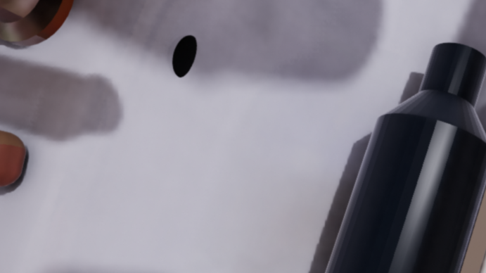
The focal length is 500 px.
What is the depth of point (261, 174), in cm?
25.8
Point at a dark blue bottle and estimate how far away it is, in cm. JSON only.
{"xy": [439, 202], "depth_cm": 21.5}
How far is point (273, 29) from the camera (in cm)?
23.9
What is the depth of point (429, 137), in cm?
21.8
